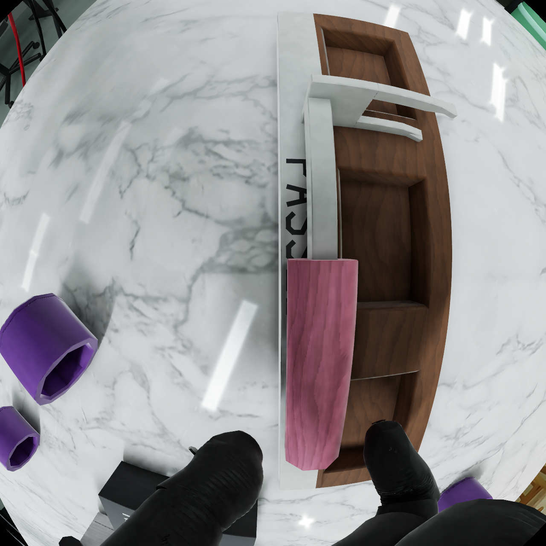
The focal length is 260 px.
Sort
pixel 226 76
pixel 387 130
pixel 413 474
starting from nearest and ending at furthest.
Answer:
pixel 413 474 < pixel 387 130 < pixel 226 76

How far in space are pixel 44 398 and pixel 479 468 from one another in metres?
0.29

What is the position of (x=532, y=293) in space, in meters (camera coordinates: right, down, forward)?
(0.173, 0.014, 0.107)

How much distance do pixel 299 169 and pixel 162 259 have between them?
0.07 m

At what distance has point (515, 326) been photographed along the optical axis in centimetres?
10.8

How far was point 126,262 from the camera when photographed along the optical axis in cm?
10.3

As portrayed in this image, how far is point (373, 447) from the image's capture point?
6.0 cm

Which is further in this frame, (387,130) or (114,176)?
(114,176)

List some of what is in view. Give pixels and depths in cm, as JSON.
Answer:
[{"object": "cap", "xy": [34, 328], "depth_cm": 6.8}, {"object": "fork", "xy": [308, 324], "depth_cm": 6.3}]

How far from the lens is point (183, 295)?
0.10m

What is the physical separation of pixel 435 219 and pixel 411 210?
0.01 meters

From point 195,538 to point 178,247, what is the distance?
100 millimetres

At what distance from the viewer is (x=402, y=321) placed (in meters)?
0.08

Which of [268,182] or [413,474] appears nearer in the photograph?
[413,474]

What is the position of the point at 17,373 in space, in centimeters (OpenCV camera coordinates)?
(-10.4, 4.1, 6.0)

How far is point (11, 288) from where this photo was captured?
0.10 m

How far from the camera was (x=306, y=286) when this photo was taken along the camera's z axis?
2.49 inches

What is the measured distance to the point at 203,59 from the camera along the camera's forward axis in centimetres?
9.7
